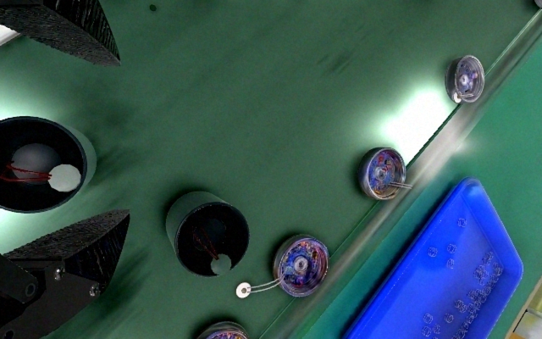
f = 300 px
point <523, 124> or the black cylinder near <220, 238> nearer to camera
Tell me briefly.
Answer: The black cylinder near <220, 238>.
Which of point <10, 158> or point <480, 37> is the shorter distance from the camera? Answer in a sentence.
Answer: Point <10, 158> is closer to the camera.
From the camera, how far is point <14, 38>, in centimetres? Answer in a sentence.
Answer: I'd say 24.0 cm.
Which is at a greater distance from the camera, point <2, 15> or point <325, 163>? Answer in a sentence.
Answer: Point <325, 163> is further away.
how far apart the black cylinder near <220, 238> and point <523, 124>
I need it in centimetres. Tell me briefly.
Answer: About 58.5 cm apart.
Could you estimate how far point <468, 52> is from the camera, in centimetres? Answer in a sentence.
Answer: It's 47.2 cm away.
